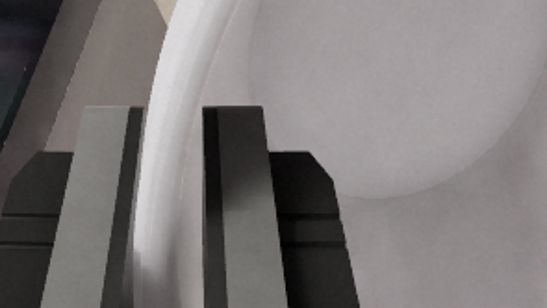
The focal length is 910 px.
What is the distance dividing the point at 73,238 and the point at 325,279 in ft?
0.08

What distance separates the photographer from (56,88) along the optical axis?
14.42 inches

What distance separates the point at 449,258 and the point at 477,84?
0.102 feet

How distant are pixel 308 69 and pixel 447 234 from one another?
0.04 meters

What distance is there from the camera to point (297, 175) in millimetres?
97

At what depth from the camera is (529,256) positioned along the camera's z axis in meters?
0.17

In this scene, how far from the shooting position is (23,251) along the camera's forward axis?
0.09m

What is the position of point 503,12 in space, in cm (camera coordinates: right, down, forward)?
(3.9, -2.5, 15.9)

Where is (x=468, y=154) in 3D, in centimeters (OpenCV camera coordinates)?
(3.5, 0.0, 17.0)

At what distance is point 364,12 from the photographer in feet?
0.49

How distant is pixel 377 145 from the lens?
16.0 cm

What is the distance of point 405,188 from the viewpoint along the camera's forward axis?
0.17 meters

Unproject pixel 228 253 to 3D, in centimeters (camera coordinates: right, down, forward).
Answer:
(-0.4, 0.9, 8.2)

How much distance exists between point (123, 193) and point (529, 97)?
0.341 ft

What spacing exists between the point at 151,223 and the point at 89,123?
0.02 metres

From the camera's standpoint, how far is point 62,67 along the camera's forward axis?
14.61 inches

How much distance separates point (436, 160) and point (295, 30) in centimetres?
4.0

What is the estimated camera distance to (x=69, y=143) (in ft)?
1.22
